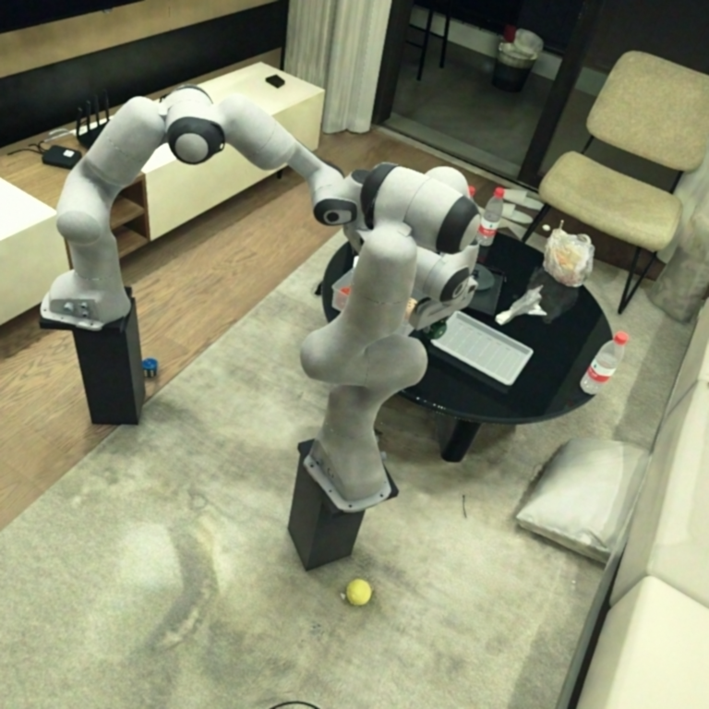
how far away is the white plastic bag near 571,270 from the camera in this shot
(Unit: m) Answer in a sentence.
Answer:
The distance between the lens and the white plastic bag near 571,270 is 2.12 m.
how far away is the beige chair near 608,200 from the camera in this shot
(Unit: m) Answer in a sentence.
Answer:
The distance between the lens and the beige chair near 608,200 is 2.75 m.
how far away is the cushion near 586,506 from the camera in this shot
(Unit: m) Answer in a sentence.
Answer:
The distance between the lens and the cushion near 586,506 is 1.87 m.
